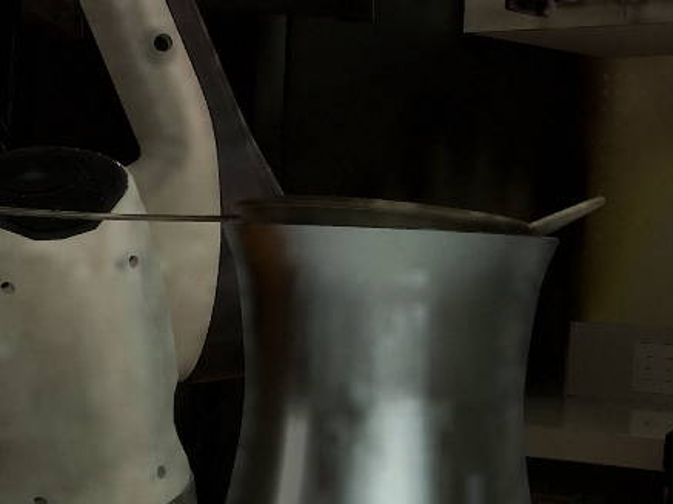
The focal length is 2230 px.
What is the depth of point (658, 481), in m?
2.436
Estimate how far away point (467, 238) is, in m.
0.497
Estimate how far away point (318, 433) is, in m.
0.502
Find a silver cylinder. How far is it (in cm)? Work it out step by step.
Location: (405, 413)
Edges: (231, 480), (529, 489)
Apparent size = √((529 - 231)² + (489 - 480)²) = 298 px
True size ≈ 7.0 cm
Depth = focal length × true size / apparent size = 2230 × 7.0 / 298 = 52.4 cm
